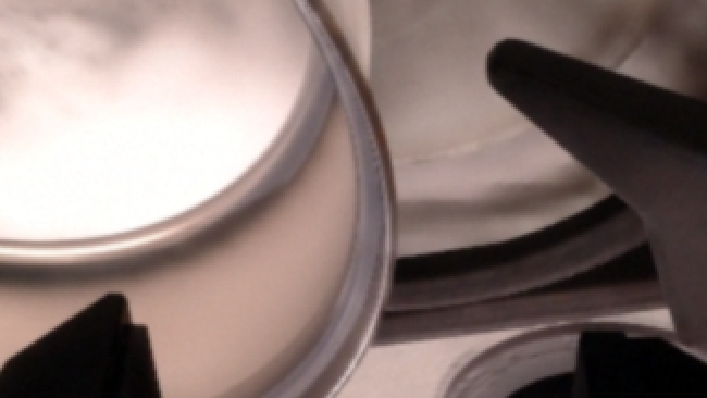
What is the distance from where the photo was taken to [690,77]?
6.39 inches

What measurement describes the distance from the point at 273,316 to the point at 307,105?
22 mm

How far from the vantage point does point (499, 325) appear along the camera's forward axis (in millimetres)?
182

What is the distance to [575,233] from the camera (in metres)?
0.16

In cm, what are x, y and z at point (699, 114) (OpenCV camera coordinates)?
(3.7, -0.9, 14.8)

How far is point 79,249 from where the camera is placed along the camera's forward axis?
16.6cm

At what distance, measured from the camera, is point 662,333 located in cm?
19.3

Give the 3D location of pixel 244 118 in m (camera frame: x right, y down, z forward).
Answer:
(-0.011, -0.008, 0.148)

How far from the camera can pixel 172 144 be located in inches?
5.99

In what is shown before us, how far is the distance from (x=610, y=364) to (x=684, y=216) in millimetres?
64

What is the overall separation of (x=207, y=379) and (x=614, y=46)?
5.7cm

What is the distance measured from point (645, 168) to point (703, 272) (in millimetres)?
18

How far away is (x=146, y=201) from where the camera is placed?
0.16 metres

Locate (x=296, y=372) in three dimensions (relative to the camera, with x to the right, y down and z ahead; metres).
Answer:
(-0.005, 0.016, 0.134)

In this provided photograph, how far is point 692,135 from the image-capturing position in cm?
14.6

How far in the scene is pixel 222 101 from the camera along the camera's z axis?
0.15 meters

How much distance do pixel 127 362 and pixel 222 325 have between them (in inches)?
2.32
